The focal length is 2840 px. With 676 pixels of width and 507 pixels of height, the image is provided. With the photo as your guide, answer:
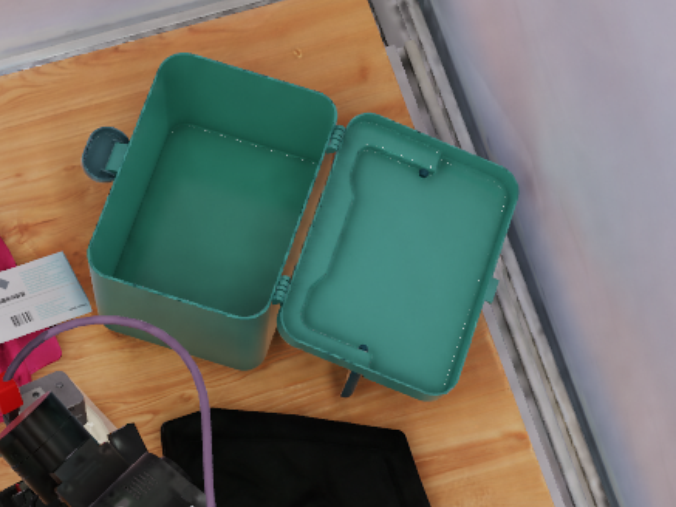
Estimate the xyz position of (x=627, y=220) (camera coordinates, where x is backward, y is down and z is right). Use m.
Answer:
(-2.134, -0.025, 0.217)

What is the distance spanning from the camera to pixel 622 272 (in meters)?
2.19

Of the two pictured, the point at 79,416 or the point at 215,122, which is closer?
the point at 79,416

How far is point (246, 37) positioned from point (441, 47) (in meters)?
0.20

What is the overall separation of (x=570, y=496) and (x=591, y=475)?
1.57 inches

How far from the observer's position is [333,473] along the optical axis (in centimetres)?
233.2

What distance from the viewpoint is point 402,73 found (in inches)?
99.47

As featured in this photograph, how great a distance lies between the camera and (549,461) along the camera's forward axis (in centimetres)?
238.8

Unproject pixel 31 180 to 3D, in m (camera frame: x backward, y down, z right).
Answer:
(-2.451, -0.064, -0.265)

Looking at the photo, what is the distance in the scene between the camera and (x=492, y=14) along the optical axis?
7.804ft

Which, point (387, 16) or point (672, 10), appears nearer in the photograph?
point (672, 10)

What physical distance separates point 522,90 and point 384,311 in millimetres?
216

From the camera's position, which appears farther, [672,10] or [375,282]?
[375,282]

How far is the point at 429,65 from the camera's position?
257.3cm

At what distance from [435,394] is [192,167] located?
0.33 metres

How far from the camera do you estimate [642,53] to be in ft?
6.49

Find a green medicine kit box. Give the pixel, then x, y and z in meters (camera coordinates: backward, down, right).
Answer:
(229,197), at (-2.447, -0.049, -0.093)

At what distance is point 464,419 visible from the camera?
2.38 meters
